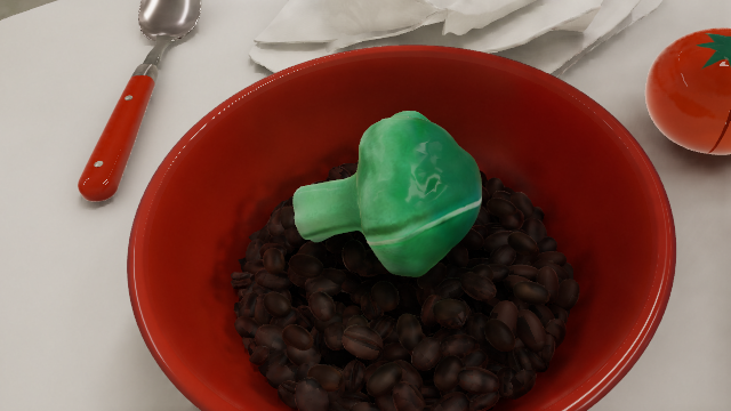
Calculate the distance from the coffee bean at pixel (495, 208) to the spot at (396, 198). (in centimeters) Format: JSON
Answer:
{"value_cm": 6.7}
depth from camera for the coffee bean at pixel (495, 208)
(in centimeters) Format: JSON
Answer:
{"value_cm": 20.8}
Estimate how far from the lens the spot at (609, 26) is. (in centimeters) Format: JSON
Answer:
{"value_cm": 29.8}
